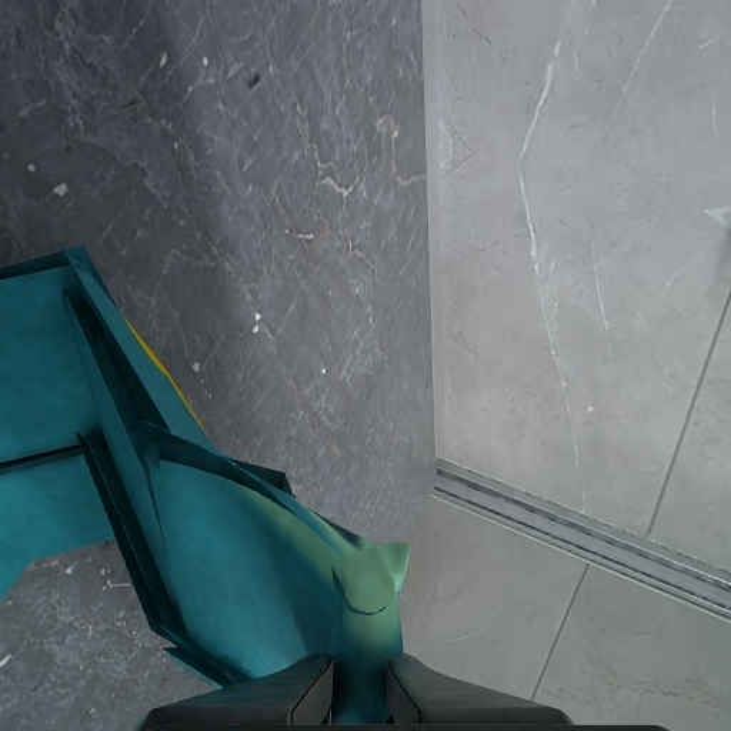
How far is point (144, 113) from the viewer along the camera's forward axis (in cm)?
33.4

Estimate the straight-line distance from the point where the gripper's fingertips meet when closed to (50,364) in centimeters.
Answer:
14.6

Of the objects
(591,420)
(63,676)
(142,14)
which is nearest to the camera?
(142,14)

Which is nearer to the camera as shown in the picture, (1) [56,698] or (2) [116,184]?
(2) [116,184]

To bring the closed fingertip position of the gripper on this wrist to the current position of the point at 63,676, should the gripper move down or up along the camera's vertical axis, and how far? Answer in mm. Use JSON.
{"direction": "down", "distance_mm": 84}

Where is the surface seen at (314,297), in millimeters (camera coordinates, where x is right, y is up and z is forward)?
(-31, 42, 519)

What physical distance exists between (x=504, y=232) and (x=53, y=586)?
0.439 m

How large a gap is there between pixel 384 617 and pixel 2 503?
0.641 ft

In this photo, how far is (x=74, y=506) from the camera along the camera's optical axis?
0.322 metres

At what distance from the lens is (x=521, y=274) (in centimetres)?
70.2

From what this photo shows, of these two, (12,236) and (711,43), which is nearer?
(12,236)

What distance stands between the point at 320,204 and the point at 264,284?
6.2 cm

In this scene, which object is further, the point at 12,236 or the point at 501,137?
the point at 501,137

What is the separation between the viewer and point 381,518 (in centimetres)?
79.3

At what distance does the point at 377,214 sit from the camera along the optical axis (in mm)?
560

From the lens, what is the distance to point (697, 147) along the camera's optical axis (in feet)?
1.780

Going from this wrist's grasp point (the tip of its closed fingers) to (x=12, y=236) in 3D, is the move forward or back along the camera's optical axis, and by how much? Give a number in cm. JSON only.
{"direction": "forward", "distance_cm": 11.4}

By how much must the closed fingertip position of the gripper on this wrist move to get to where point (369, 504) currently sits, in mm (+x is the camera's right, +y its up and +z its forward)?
(4, -55, 564)

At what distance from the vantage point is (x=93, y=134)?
0.314 meters

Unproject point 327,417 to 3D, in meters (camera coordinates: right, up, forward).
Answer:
(-0.027, -0.037, 0.598)

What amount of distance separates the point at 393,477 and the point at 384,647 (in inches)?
24.38

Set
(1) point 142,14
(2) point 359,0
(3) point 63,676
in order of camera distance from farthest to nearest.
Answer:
(2) point 359,0, (3) point 63,676, (1) point 142,14

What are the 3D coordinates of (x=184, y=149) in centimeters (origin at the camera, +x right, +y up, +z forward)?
(-7.7, 9.3, 36.3)

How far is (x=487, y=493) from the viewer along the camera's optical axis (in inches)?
37.80

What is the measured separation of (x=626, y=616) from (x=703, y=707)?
0.357 feet

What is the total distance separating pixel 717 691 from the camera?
2.703 feet

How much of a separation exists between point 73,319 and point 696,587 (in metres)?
0.784
